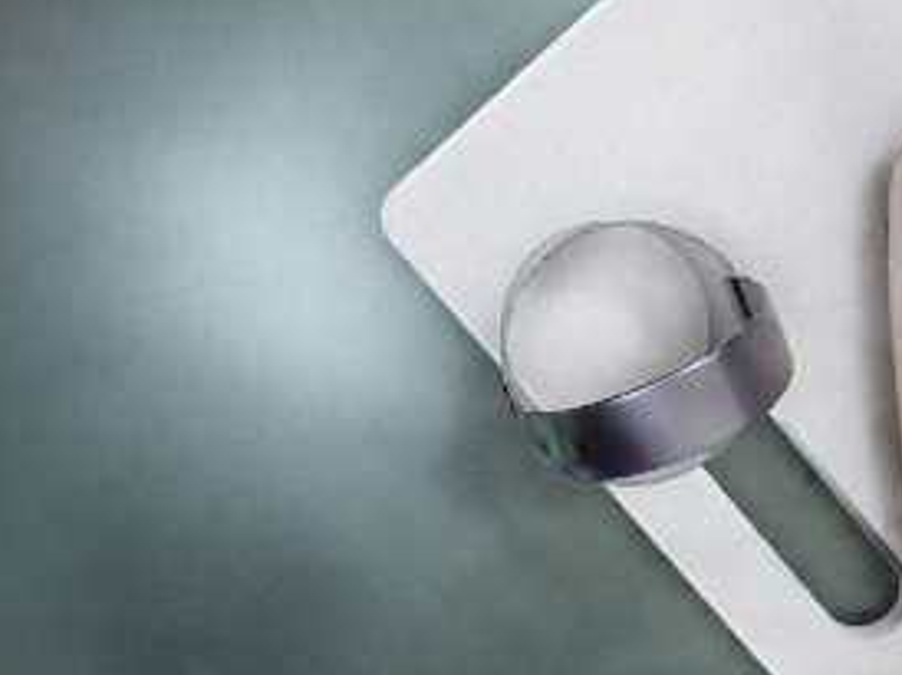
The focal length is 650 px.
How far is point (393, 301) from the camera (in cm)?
17.2
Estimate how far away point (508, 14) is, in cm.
15.9
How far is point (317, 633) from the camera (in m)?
0.191
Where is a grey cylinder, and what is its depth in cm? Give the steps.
Location: (745, 314)
Edge pixels: (510, 408), (760, 283)
Size in the image = √((760 - 510)² + (408 - 283)²) = 280 px
True size ≈ 5.5 cm
Depth = focal length · true size / size in the image = 650 · 5.5 / 280 = 12.8 cm
